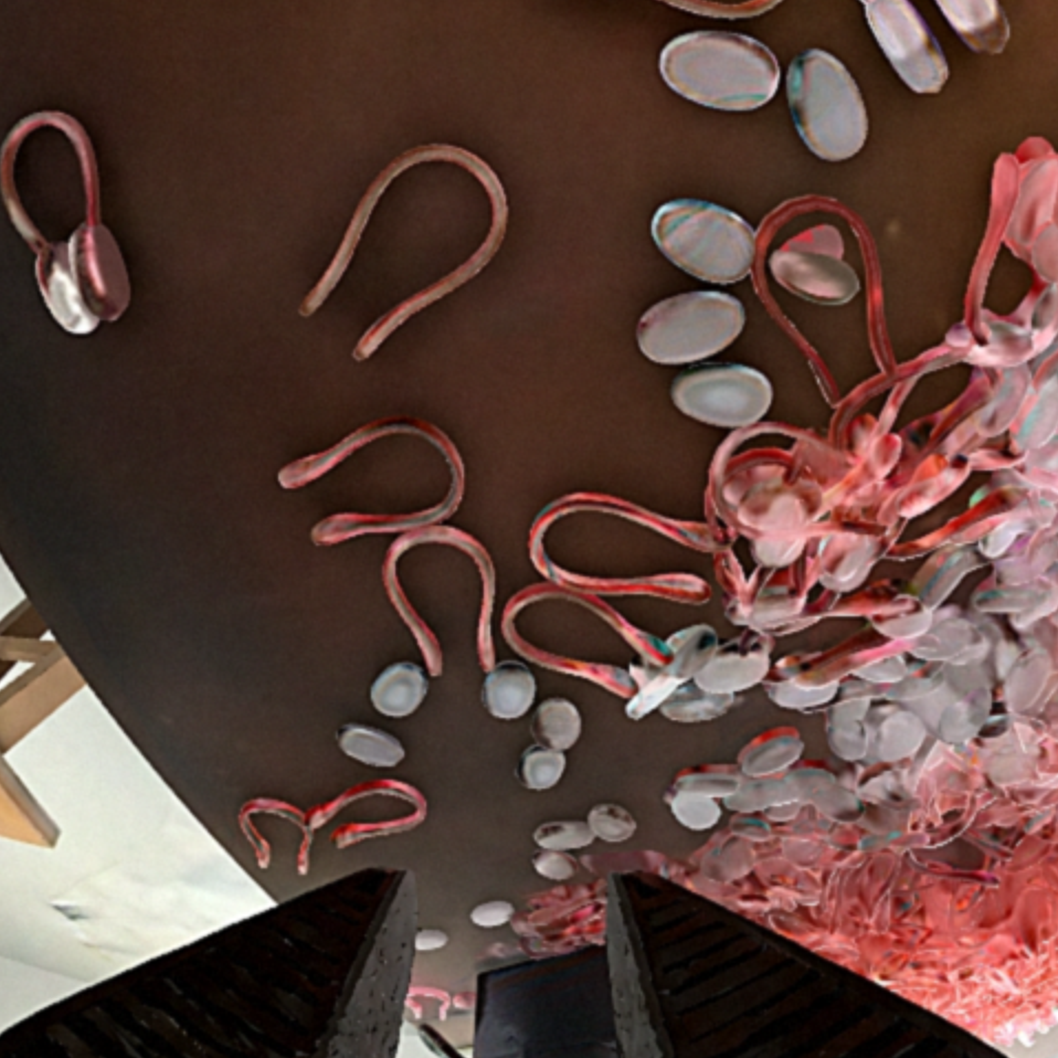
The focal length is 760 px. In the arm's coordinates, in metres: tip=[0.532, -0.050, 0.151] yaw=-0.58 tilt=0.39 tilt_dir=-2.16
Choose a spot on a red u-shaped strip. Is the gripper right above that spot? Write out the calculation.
Red u-shaped strip: at (343, 833)
Where the gripper would land: (522, 523)
Offset right in the image ~ -0.055 m
Offset up in the image ~ -0.113 m
Image right, in the arm's axes = (cos(yaw), sin(yaw)) = (cos(-0.58), sin(-0.58)) = (0.836, -0.548)
Image up, in the arm's axes = (-sin(yaw), cos(yaw)) = (0.548, 0.836)
Move = offset right * image right + offset up * image up = -0.055 * (0.836, -0.548) + (-0.113) * (0.548, 0.836) = (-0.108, -0.064) m
Target = tip + move = (0.532, -0.050) + (-0.108, -0.064) = (0.424, -0.114) m
Length of the move = sqrt((-0.108)**2 + (-0.064)**2) = 0.126 m
Lined up (within 0.02 m)? 0.126 >= 0.02, so no
